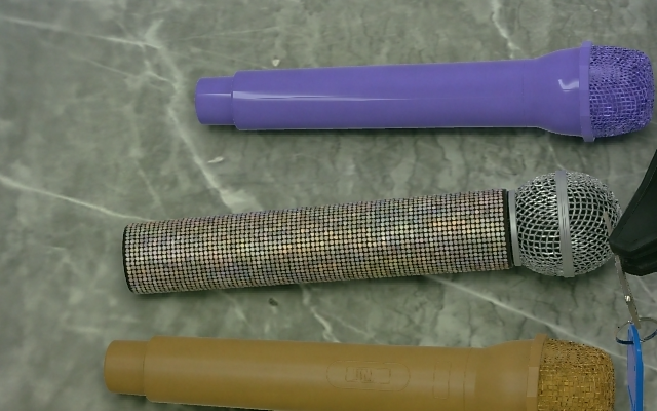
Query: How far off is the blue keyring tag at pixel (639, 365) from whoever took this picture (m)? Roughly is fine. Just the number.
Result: 0.84
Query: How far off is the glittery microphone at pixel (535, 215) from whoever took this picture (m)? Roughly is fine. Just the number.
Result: 1.01
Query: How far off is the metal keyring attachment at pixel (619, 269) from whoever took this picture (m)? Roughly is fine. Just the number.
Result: 0.83
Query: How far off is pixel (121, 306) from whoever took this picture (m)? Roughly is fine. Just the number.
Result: 1.06
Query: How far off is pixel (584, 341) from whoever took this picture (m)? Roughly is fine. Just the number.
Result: 1.01
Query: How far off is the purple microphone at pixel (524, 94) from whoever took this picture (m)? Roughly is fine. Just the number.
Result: 1.08
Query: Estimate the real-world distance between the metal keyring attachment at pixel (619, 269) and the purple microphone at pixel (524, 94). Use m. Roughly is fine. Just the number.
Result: 0.27
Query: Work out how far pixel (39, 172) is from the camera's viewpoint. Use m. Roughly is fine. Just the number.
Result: 1.13
